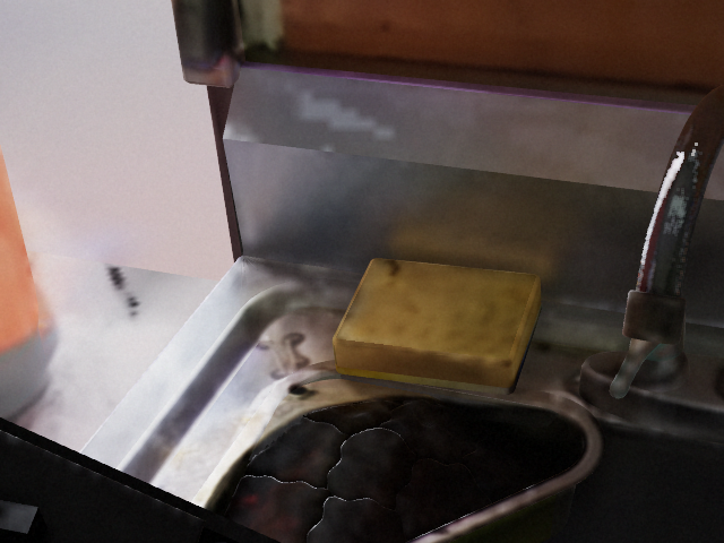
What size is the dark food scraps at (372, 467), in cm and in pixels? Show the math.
Real size ≈ 3.8 cm
Endpoints: (341, 453), (407, 484)
Size in pixels = √((407 − 341)² + (484 − 453)²) = 73 px
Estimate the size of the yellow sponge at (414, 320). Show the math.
Real size ≈ 10.2 cm
Endpoints: (345, 312), (532, 336)
Size in pixels = √((532 − 345)² + (336 − 312)²) = 189 px
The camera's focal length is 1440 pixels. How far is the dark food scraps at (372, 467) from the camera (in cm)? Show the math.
Distance from the camera = focal length × real size / size in pixels = 1440 × 3.8 / 73 = 75.0 cm
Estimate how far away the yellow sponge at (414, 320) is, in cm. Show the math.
Distance from the camera = focal length × real size / size in pixels = 1440 × 10.2 / 189 = 77.7 cm
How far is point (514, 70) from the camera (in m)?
0.780
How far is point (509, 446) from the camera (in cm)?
75.1
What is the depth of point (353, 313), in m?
0.781
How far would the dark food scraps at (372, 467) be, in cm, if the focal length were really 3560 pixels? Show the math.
Distance from the camera = focal length × real size / size in pixels = 3560 × 3.8 / 73 = 185.3 cm
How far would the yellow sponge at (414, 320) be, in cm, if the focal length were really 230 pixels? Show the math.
Distance from the camera = focal length × real size / size in pixels = 230 × 10.2 / 189 = 12.4 cm
